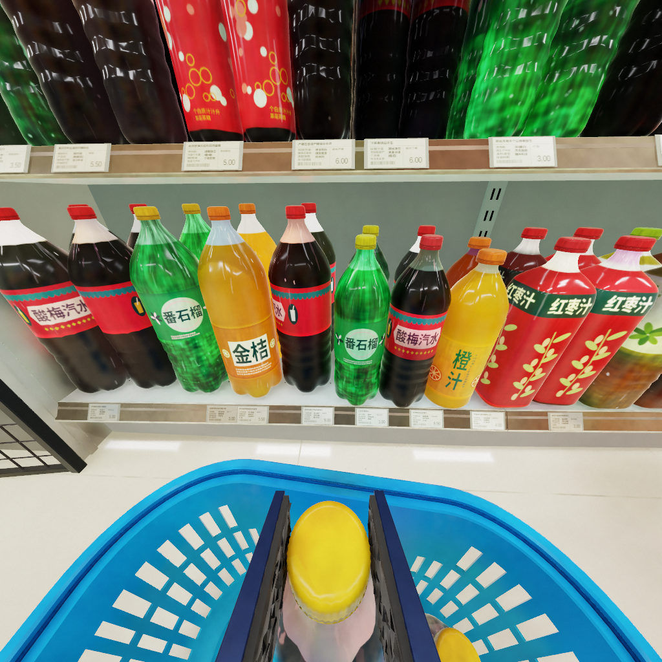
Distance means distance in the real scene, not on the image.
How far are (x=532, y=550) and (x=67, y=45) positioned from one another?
62.6 cm

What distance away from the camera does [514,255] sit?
0.43m

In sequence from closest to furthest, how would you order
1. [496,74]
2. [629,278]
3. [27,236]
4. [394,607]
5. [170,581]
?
[394,607], [496,74], [170,581], [629,278], [27,236]

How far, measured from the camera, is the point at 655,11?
19.5cm

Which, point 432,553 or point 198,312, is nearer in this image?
point 432,553

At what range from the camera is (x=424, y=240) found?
1.006 ft

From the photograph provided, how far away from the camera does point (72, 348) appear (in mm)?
408

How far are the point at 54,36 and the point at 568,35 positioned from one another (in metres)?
0.48

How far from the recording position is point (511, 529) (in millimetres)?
202

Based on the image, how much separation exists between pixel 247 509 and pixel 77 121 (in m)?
0.46

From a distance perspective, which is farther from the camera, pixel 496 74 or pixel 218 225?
pixel 218 225

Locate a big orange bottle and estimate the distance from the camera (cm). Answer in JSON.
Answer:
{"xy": [222, 293], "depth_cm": 33.4}

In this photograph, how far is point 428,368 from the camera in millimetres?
392

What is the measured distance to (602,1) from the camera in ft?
0.63

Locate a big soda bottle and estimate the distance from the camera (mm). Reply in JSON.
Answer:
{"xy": [298, 310], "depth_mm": 363}

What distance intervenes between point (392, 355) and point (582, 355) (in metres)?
0.31

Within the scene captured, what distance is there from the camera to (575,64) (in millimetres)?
211

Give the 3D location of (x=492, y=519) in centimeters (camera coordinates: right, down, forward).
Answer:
(14.8, 17.2, 20.7)

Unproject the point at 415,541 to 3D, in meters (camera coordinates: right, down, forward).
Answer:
(0.092, 0.228, 0.246)

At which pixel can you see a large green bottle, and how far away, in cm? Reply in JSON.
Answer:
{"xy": [359, 328], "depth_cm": 34.2}
